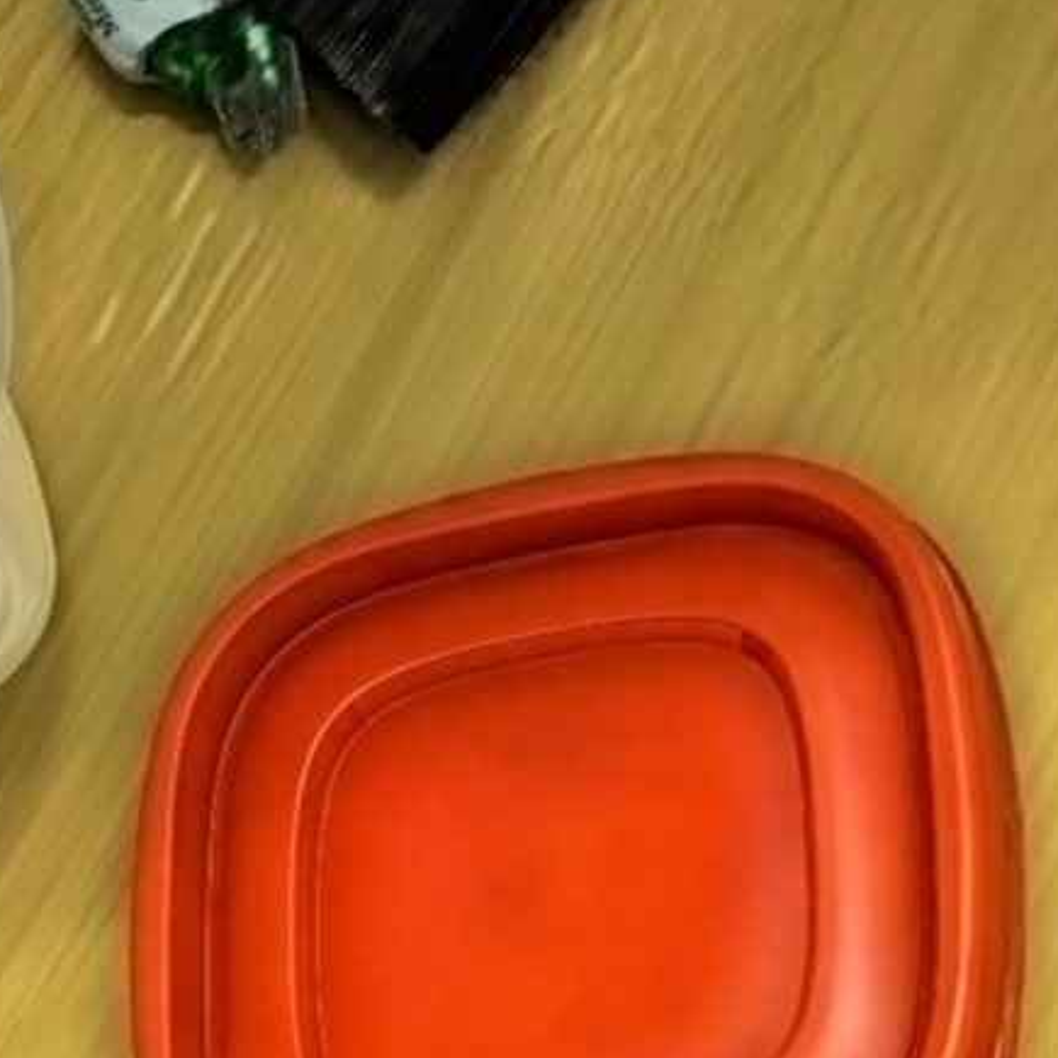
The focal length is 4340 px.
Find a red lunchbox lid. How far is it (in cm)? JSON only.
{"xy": [480, 1044], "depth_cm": 53.6}
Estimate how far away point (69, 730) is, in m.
0.585
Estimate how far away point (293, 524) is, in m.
0.583
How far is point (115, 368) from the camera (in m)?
0.603
